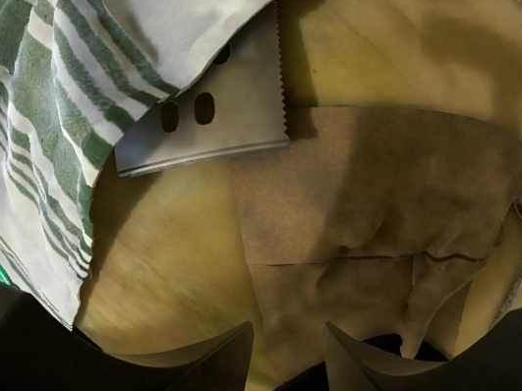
Query: Verify: TCP axis passes within 30 millimetres of the brown paper located at (x=405, y=236). (Y/N)
Result: N
Query: How far left or right of the fingertips is the point at (x=340, y=262)?
Result: 29 millimetres to the right
Query: Find the offset of the point at (x=495, y=252) from the fingertip point, expressed in the gripper frame.
Result: 145 millimetres to the right; 16 millimetres up; 34 millimetres forward
Query: How far is the point at (x=70, y=173) laterally from where the fingertips are?
Result: 128 millimetres to the left
Query: How much further along its pointing direction must the tool tip go to reach the level of the brown paper located at (x=405, y=236)?
Result: 32 millimetres
Query: depth from camera for the point at (x=70, y=173)
Result: 105 millimetres
Query: What's the image-vertical offset of the point at (x=70, y=173) from the gripper's line in the wrist camera?
Result: 78 millimetres up
